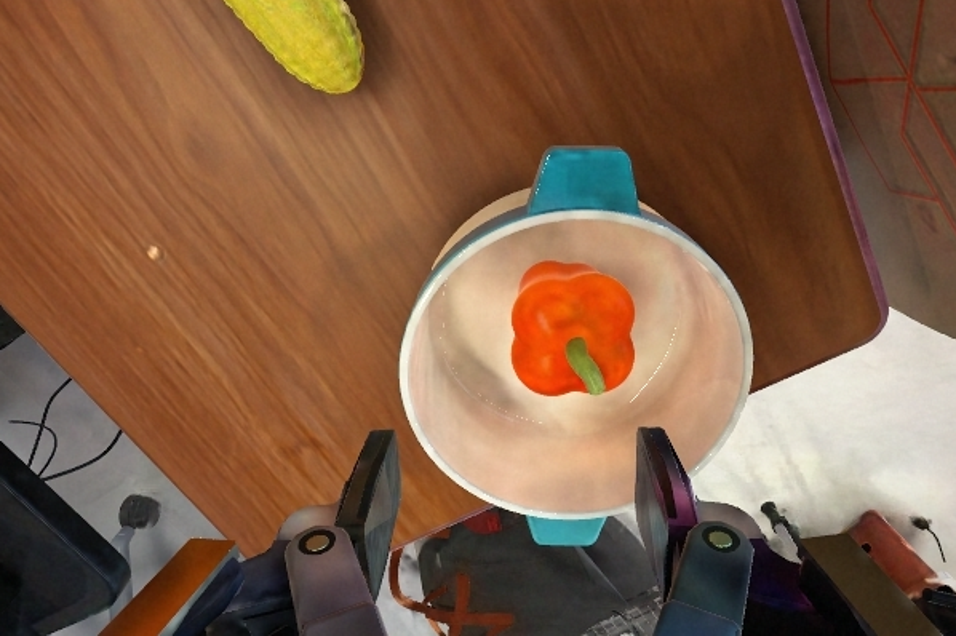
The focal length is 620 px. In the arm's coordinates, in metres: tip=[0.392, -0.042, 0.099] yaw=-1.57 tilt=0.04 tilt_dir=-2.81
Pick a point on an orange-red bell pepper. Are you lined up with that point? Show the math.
Orange-red bell pepper: at (589, 345)
Spot straight below the gripper: (511, 292)
Error right in the picture ≈ 0.026 m
Error up in the picture ≈ 0.002 m
Picture right, in the arm's axes = (cos(yaw), sin(yaw)) = (cos(-1.57), sin(-1.57)) = (0.001, -1.000)
Picture up, in the arm's axes = (-sin(yaw), cos(yaw)) = (1.000, 0.001)
Move = error right × picture right + error up × picture up = 0.026 × (0.001, -1.000) + 0.002 × (1.000, 0.001) = (0.002, -0.026) m
Target = tip + move = (0.392, -0.042) + (0.002, -0.026) = (0.394, -0.068) m
Length of the move = √(0.002² + (-0.026)²) = 0.026 m
Lined up (within 0.02 m)? 0.026 ≥ 0.02, so no
